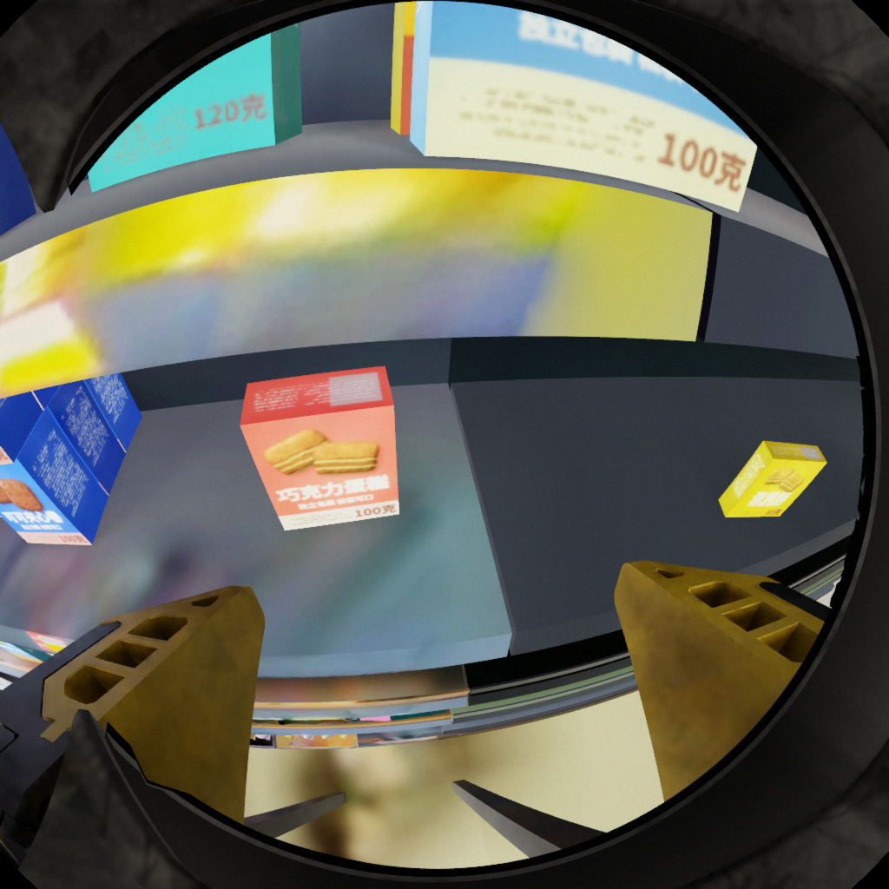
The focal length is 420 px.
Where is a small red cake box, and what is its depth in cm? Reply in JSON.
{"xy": [337, 421], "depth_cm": 22.7}
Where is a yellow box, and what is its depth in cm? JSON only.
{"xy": [786, 466], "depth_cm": 26.3}
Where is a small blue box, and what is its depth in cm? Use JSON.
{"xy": [108, 453], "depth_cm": 29.7}
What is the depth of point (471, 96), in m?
0.060
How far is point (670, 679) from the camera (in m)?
0.069
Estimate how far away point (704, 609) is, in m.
0.063
